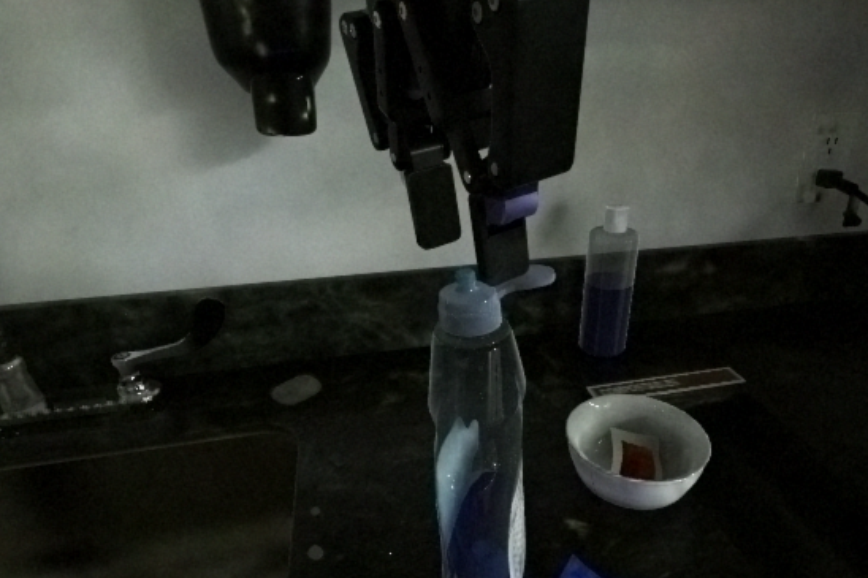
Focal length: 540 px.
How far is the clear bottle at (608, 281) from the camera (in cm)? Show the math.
Actual size: about 15.2 cm
Edge pixels: (601, 356), (614, 233)
Apparent size = sqrt((614 - 601)^2 + (356 - 233)^2) = 124 px
Depth = focal length * actual size / apparent size = 540 * 15.2 / 124 = 66.2 cm
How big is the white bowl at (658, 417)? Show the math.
Actual size: about 11.2 cm
Edge pixels: (570, 452), (710, 452)
Apparent size = 710 - 570 = 140 px
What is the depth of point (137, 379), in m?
0.556
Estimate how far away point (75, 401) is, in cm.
54.8
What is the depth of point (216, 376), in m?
0.634
